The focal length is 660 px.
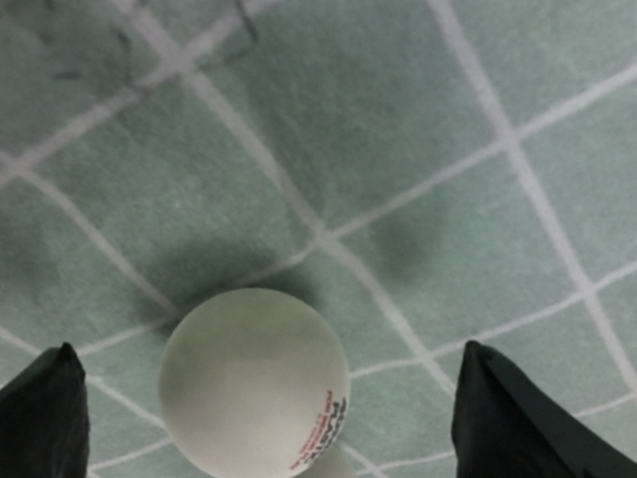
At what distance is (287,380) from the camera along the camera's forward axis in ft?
0.391

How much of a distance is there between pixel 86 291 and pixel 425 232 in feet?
0.244

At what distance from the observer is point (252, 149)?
12.0cm

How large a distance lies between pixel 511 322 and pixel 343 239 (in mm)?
48

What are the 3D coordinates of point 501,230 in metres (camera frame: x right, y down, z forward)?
(0.037, -0.002, 0.136)

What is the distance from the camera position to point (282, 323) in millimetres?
125

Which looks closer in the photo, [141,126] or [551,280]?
[141,126]

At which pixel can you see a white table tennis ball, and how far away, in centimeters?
(216, 399), 11.8 centimeters

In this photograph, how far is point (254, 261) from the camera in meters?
0.137

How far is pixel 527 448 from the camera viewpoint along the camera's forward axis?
99 millimetres

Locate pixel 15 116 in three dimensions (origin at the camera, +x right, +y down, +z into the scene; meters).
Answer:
(-0.053, -0.022, 0.111)

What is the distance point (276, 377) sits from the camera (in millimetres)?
119

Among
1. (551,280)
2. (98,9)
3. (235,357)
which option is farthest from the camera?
(551,280)

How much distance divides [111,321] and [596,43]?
11.3cm

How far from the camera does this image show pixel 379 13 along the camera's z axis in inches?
4.02

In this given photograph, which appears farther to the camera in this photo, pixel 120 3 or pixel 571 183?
pixel 571 183

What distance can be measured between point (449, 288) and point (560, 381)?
0.049m

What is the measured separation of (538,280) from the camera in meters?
0.146
